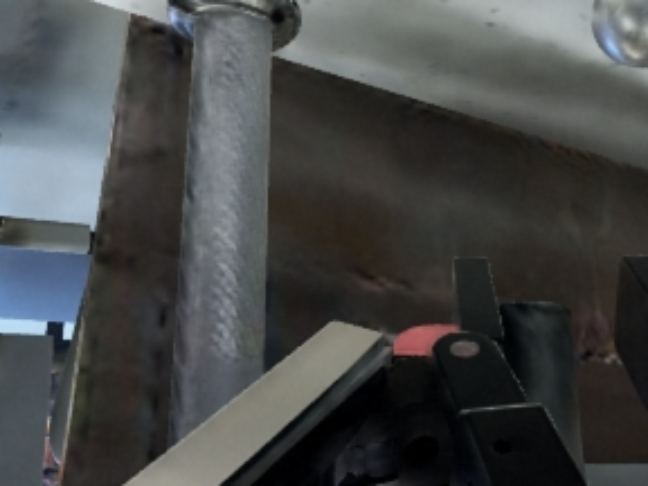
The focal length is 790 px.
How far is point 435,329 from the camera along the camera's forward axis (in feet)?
0.45

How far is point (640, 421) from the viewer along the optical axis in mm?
339

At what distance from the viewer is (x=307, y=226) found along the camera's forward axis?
28.5cm

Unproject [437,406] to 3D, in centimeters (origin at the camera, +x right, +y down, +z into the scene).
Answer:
(1.7, 2.5, 11.9)

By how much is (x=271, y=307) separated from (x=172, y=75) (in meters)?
0.09

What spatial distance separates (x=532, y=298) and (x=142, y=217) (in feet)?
0.54

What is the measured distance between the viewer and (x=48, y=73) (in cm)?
146.6

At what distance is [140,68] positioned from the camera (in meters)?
0.27

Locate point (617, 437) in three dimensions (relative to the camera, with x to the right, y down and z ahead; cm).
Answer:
(12.7, 8.4, 33.0)

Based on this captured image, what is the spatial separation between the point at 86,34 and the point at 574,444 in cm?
132.1

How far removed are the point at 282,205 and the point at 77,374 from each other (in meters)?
0.09

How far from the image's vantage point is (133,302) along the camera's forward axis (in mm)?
249

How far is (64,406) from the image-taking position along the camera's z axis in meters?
0.78

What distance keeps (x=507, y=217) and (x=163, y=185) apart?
147mm

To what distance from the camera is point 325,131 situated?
0.980 ft

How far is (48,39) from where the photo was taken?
1.36m

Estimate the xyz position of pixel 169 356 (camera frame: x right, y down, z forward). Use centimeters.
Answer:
(-4.6, 3.5, 25.0)
